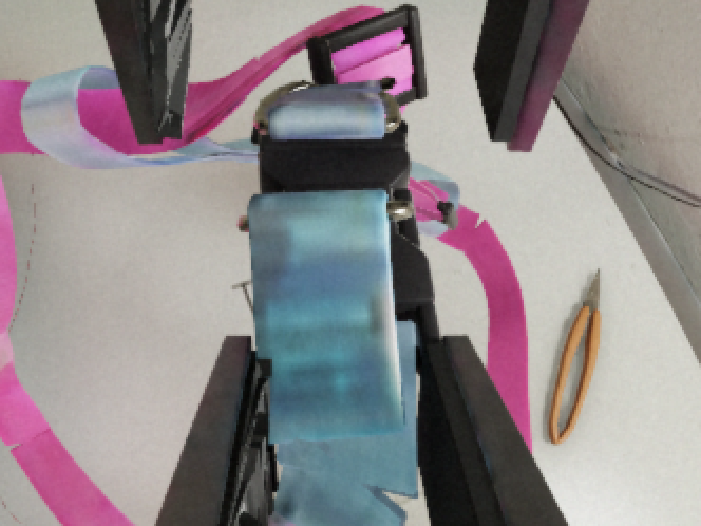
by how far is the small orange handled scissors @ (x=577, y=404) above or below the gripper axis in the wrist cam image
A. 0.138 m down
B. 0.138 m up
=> A. 0.138 m down
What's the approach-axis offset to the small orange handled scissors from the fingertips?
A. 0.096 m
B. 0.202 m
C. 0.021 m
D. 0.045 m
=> B. 0.202 m
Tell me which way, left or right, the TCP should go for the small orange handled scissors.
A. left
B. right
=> B. right
